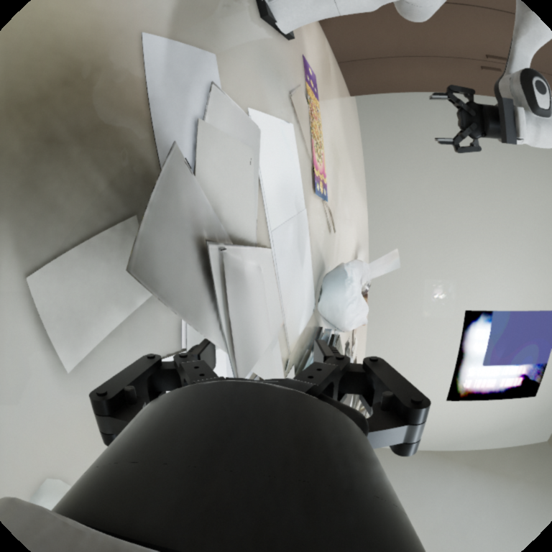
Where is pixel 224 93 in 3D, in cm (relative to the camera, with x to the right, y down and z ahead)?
(-6.6, -23.4, 26.3)

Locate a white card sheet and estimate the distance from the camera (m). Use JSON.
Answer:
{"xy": [272, 175], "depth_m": 0.397}

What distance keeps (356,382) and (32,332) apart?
19.7 cm

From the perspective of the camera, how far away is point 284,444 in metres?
0.033

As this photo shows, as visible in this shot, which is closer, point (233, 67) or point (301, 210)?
point (233, 67)

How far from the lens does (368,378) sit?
4.82 inches

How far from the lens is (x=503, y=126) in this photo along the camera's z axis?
0.917 feet

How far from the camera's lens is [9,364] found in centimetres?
8.6

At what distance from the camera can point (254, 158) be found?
1.101 feet

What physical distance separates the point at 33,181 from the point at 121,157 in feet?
0.251

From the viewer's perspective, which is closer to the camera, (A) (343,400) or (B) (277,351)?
(A) (343,400)

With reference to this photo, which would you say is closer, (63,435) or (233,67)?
(63,435)

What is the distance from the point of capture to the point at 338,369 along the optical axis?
0.367 feet

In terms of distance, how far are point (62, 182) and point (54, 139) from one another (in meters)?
0.032

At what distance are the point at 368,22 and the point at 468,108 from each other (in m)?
1.083

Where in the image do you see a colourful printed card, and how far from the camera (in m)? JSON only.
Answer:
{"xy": [318, 172], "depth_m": 0.646}

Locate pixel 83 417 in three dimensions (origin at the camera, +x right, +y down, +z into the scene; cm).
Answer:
(-14.2, 10.5, 12.9)

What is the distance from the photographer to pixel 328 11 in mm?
322

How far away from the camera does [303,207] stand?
0.542 m
